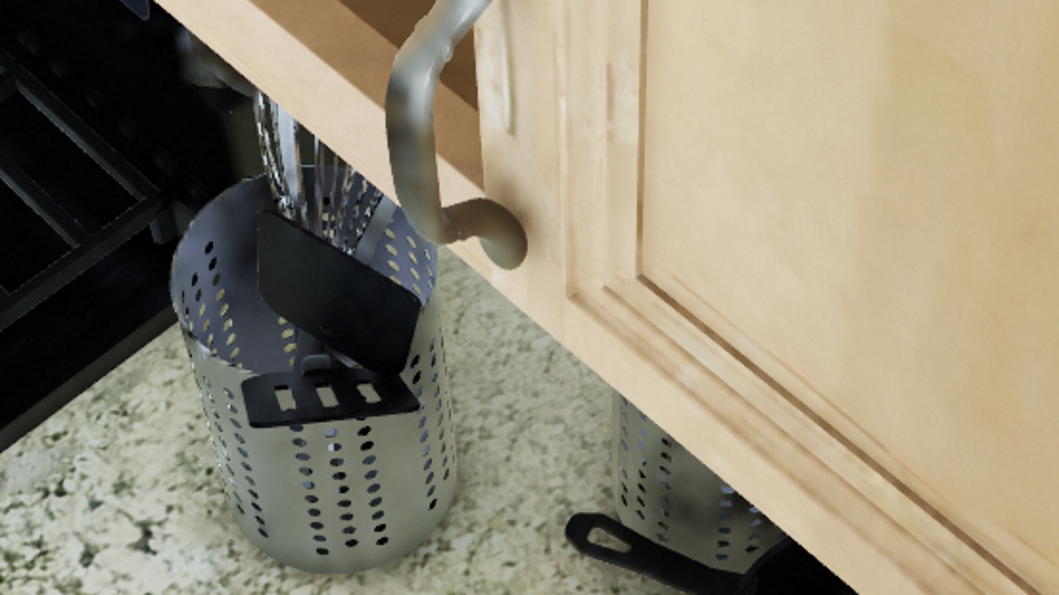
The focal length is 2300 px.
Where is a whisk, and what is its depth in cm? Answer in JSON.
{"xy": [256, 93], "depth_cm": 99.3}
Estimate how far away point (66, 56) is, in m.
1.32
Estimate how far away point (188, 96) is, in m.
1.20
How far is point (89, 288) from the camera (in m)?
1.26
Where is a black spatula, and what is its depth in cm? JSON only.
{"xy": [371, 306], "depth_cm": 90.9}
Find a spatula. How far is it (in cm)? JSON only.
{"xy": [340, 382], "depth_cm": 94.1}
